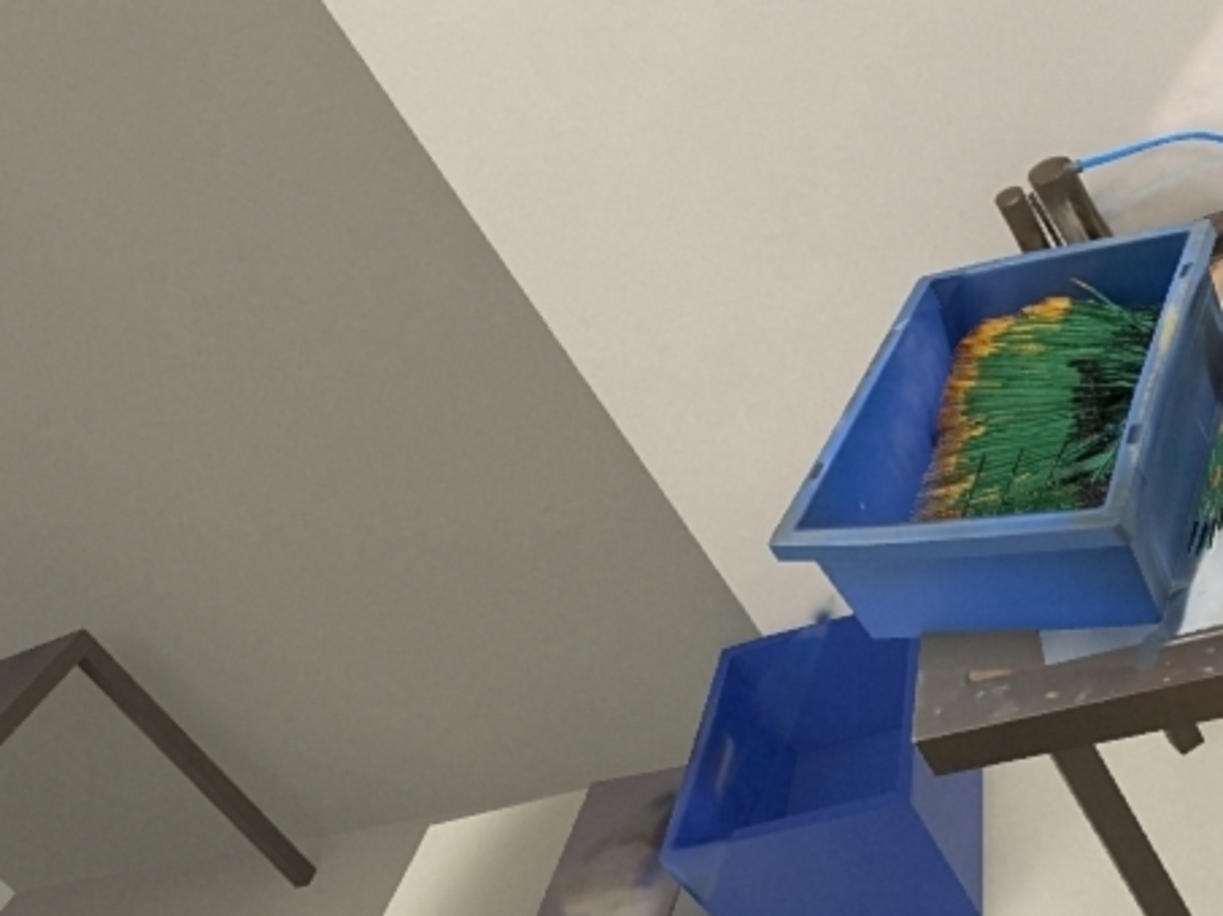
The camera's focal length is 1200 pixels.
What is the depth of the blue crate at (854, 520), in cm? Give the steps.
Real size ≈ 35.0 cm
Edges: (826, 441), (1211, 420)
Apparent size = sqrt((1211 - 826)^2 + (441 - 420)^2) = 386 px
Depth = focal length * real size / apparent size = 1200 * 35.0 / 386 = 108.8 cm
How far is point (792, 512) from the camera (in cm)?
106.4
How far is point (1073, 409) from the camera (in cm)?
116.2
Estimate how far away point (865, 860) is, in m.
1.638
